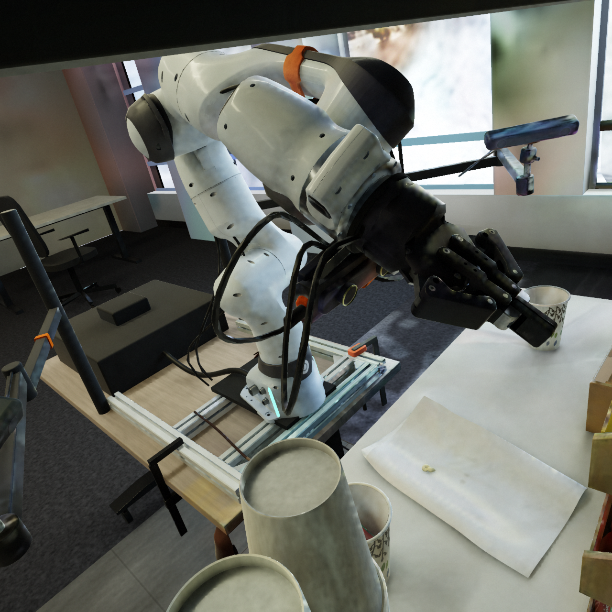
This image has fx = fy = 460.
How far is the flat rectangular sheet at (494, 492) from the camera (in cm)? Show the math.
Real size ≈ 28.5 cm
Endpoints: (394, 428), (558, 534)
Apparent size = √((558 - 394)² + (534 - 428)²) = 195 px
Distance from the camera = focal length × real size / apparent size = 460 × 28.5 / 195 = 67.2 cm
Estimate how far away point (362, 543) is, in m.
0.274
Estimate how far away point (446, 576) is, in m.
0.576
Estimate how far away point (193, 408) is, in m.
1.233
